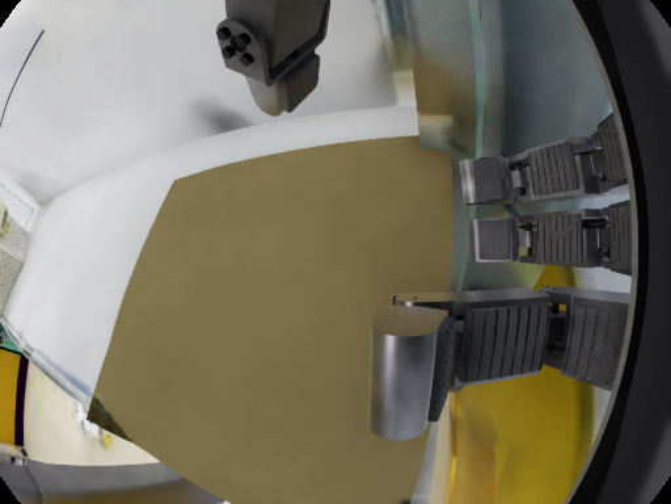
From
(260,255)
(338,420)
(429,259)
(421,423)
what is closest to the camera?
(421,423)

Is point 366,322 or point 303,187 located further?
point 303,187

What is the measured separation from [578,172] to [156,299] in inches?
9.62

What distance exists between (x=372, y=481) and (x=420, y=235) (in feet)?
0.398

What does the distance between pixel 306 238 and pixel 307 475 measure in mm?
123

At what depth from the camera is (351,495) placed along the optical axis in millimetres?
89

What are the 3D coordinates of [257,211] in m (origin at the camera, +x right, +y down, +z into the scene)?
(-0.050, -0.026, 0.173)

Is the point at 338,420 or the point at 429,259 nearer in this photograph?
the point at 338,420

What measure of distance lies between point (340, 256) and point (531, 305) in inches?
3.83

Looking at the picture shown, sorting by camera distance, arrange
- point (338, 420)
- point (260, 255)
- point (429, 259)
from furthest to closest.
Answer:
1. point (260, 255)
2. point (429, 259)
3. point (338, 420)

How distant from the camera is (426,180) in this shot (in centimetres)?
15.4

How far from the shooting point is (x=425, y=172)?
0.157 metres

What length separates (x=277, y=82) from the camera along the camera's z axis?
7.4 centimetres

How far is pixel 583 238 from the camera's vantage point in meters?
0.083

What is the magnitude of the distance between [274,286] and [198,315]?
0.052 metres

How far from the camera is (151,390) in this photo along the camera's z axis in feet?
0.427

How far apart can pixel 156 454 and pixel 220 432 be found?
57 mm

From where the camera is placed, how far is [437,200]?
0.147m

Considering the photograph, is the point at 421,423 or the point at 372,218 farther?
the point at 372,218

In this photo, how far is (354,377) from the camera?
0.115m

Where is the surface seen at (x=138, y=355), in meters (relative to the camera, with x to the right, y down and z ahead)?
(-0.131, 0.068, 0.143)

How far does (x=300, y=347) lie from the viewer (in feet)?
0.416

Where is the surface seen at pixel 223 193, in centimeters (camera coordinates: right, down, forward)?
(-8.3, -4.3, 19.1)
